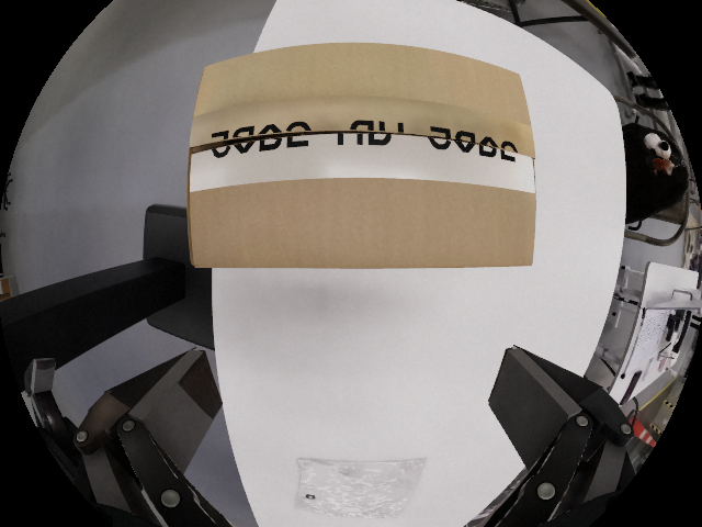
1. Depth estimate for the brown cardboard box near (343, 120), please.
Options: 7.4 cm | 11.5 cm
11.5 cm
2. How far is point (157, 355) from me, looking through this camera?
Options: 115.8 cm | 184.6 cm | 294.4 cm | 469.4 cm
115.8 cm
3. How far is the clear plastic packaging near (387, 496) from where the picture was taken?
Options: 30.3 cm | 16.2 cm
30.3 cm
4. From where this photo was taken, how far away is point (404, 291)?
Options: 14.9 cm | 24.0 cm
24.0 cm
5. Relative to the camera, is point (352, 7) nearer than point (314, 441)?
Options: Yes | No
Yes
